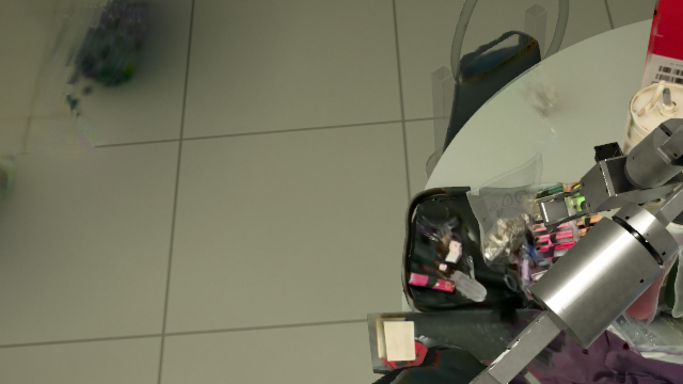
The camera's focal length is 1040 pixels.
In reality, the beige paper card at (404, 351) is 0.04 m wide.
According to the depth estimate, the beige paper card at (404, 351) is 1.52 m from the camera.
